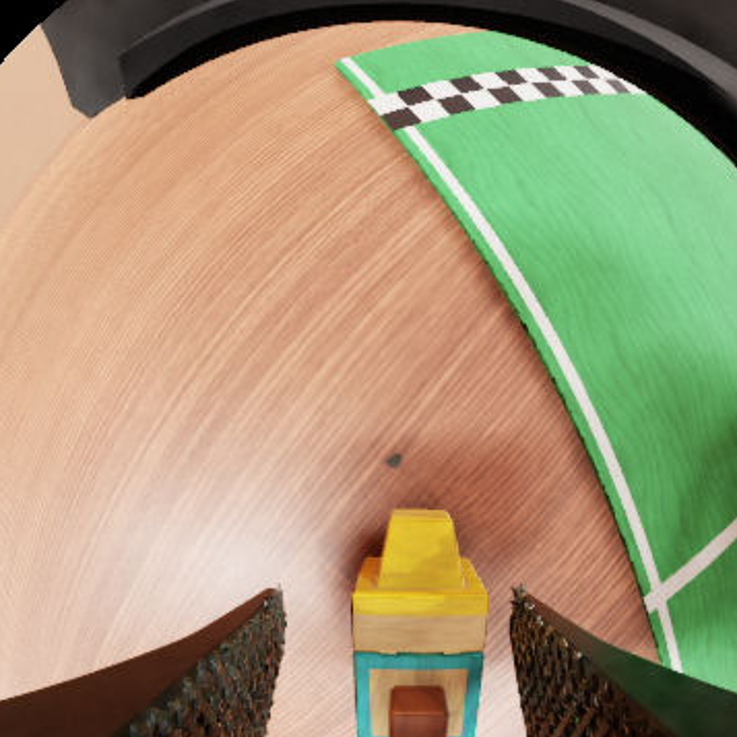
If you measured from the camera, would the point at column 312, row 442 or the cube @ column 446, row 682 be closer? the cube @ column 446, row 682
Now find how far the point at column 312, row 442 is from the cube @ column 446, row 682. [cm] 7.7 centimeters
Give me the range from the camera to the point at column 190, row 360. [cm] 12.3 centimeters
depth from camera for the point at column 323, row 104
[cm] 14.4 centimeters
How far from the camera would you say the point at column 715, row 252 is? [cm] 10.8 centimeters
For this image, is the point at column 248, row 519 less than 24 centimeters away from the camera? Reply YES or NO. YES
